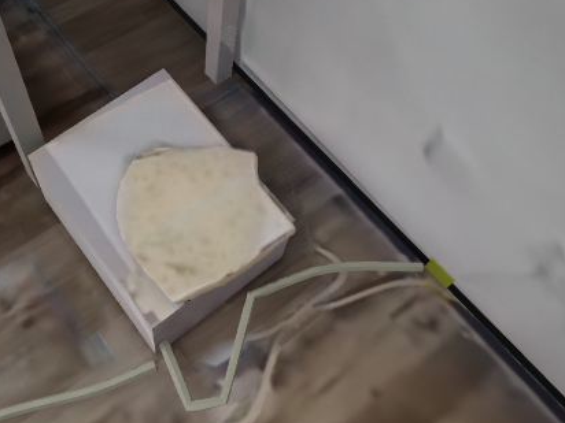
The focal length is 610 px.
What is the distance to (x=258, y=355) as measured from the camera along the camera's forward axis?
1.259m

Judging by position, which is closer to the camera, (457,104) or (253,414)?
(457,104)

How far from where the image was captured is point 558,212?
3.336 ft

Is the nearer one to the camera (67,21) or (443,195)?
(443,195)

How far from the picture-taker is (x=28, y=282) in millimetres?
1250

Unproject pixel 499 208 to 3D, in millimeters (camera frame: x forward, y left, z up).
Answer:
(1116, -382, 6)

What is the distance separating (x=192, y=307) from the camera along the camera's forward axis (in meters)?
1.144

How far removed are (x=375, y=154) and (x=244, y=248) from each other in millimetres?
390

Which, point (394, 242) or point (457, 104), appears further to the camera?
point (394, 242)

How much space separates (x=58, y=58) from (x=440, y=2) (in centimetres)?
100.8

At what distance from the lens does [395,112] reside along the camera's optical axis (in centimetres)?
118.2

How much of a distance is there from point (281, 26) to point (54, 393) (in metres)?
0.886

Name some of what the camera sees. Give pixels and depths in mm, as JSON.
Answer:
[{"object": "beige cloth", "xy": [192, 229], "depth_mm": 1102}]

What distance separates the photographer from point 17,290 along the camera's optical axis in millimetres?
1239

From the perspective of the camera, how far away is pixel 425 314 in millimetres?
1354

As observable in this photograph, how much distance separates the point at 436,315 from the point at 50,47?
1157mm

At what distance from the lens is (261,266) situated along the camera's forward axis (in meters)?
1.289

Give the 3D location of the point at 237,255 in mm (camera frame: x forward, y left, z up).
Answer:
(1089, 80, -78)
